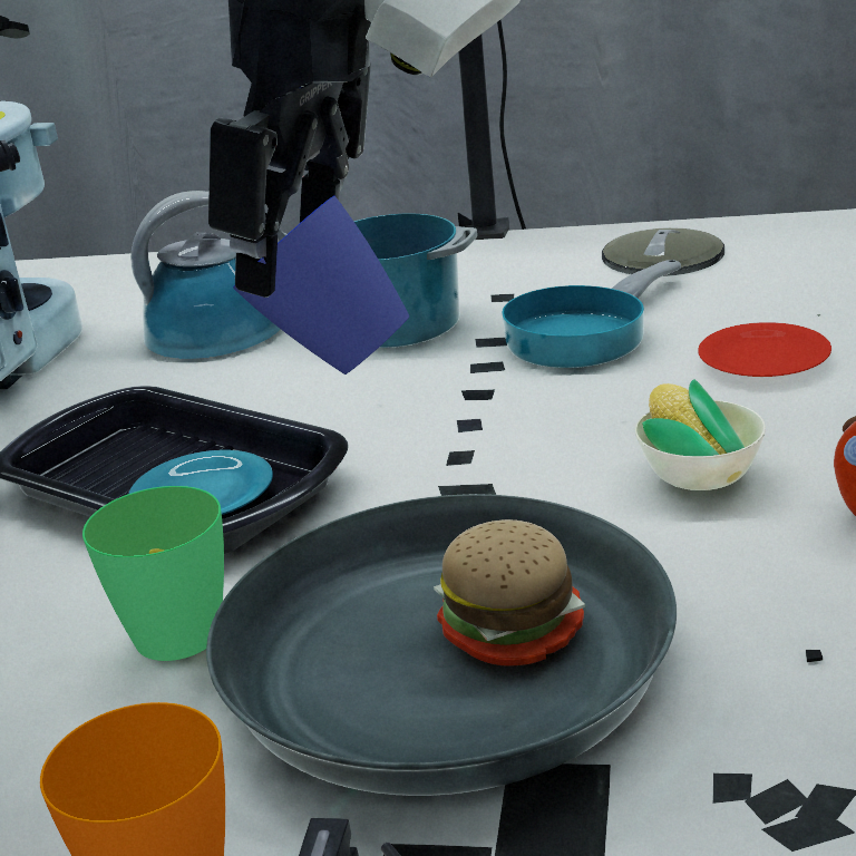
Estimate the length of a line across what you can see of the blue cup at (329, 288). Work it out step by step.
Actual span ≈ 8.0 cm
Opposite edges: (281, 239), (383, 343)
Span in pixels = sqrt((383 - 281)^2 + (343 - 239)^2) = 146 px
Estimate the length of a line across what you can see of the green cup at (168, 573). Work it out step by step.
Actual span ≈ 10.1 cm
Opposite edges: (141, 490), (195, 654)
Span in pixels = sqrt((195 - 141)^2 + (654 - 490)^2) = 173 px
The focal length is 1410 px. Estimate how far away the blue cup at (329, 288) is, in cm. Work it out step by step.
Distance = focal length * actual span / span in pixels = 1410 * 8.0 / 146 = 77.3 cm
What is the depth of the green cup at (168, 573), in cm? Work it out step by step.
Distance = focal length * actual span / span in pixels = 1410 * 10.1 / 173 = 82.3 cm
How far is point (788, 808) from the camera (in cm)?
64.5
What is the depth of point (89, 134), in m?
1.892
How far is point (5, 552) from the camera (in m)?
0.938
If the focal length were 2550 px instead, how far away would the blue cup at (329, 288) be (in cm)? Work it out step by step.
Distance = focal length * actual span / span in pixels = 2550 * 8.0 / 146 = 139.7 cm
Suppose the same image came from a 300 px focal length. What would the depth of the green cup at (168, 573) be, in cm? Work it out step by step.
Distance = focal length * actual span / span in pixels = 300 * 10.1 / 173 = 17.5 cm
